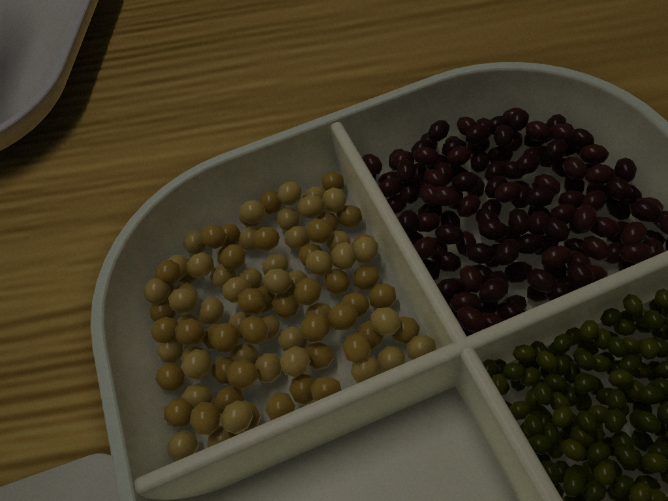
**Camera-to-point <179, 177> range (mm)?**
161 millimetres

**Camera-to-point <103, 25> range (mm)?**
243 millimetres

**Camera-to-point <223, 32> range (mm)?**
231 millimetres

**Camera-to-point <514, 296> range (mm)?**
146 millimetres

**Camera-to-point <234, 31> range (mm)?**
231 millimetres

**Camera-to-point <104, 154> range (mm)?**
202 millimetres

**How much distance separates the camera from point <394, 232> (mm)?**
145 millimetres

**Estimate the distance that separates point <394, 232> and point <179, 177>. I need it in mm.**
61 millimetres

